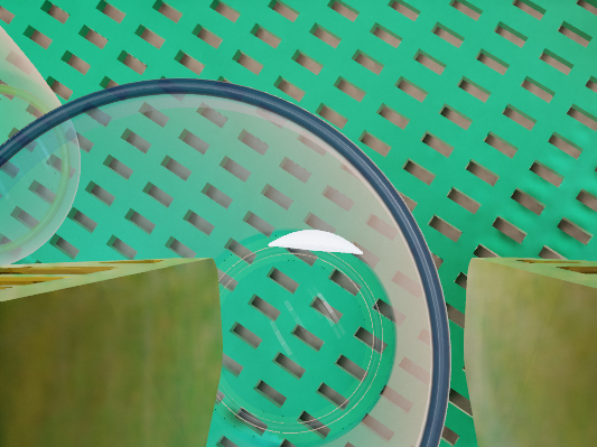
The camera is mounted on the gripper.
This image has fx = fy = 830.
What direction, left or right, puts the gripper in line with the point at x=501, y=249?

Right

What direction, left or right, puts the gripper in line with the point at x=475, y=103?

Right

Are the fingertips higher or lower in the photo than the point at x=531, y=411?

Higher

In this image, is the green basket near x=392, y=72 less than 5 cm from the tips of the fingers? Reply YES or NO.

NO

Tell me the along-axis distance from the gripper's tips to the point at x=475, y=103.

9.5 cm

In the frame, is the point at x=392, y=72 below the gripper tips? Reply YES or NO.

NO

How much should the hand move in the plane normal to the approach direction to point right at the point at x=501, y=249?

Right by 3.3 cm; down by 2.6 cm

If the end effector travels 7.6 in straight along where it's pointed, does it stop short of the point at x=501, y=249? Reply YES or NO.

NO

